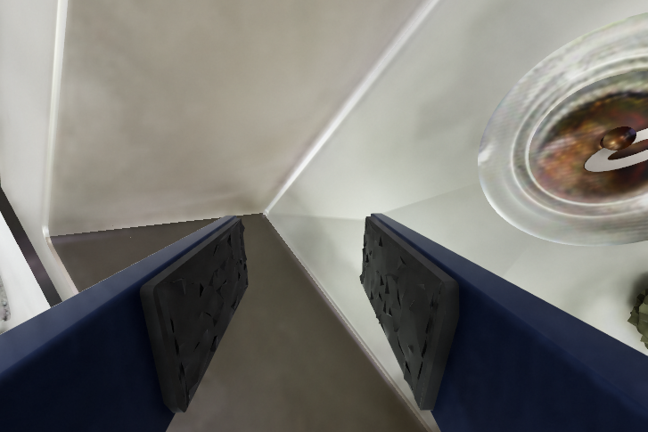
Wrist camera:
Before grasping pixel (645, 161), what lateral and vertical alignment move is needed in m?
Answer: Right: 0.222 m / up: 0.032 m
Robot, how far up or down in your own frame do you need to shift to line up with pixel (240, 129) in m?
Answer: Up: 0.055 m
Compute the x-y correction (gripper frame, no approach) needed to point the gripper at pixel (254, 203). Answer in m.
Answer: Left: 0.062 m / down: 0.014 m
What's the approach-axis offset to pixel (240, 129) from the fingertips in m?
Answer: Roughly 0.124 m
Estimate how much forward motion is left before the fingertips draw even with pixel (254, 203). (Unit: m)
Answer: Roughly 0.214 m
